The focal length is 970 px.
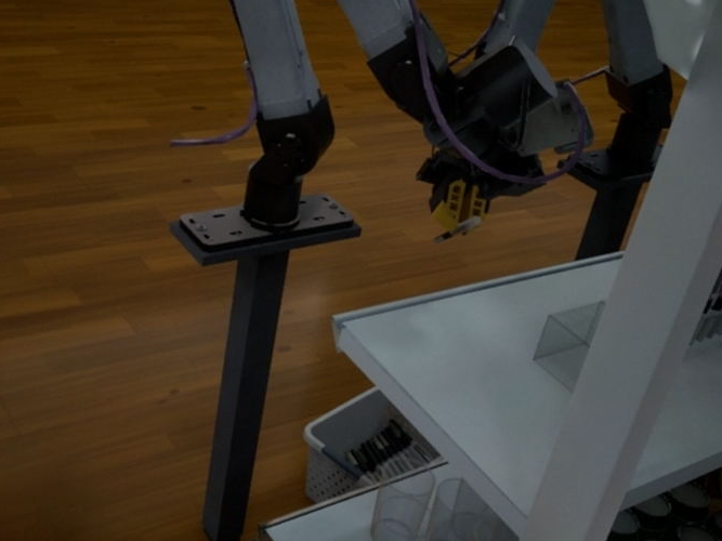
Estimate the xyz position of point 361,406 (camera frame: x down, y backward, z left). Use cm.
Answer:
(20.6, -149.2, 0.1)

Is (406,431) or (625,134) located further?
(406,431)

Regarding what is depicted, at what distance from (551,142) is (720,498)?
57.5 cm

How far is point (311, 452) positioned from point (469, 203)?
0.43 meters

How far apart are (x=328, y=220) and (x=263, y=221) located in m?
0.09

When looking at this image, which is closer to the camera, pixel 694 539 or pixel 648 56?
pixel 694 539

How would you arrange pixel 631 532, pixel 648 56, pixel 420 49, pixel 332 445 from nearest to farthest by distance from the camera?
pixel 420 49, pixel 631 532, pixel 648 56, pixel 332 445

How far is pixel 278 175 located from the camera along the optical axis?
3.374 ft

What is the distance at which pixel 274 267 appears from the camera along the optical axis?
1119 millimetres

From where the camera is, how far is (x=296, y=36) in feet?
3.24

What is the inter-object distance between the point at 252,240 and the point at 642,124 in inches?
25.52

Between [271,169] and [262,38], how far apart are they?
0.14 meters

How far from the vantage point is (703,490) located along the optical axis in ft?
4.07

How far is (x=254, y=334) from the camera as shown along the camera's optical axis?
1.16 meters

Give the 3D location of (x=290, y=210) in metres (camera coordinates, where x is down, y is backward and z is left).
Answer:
(-0.066, -1.074, 0.078)

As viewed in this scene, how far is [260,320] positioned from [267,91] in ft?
0.94

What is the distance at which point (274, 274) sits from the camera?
112.4 cm

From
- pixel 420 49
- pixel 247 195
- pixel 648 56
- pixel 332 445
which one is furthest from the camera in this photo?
pixel 332 445

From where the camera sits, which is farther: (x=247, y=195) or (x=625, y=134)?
(x=625, y=134)

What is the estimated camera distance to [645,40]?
1328mm

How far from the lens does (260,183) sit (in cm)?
105.1

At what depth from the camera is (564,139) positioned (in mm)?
1022

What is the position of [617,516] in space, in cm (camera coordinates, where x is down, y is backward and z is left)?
(28.5, -117.1, -29.6)
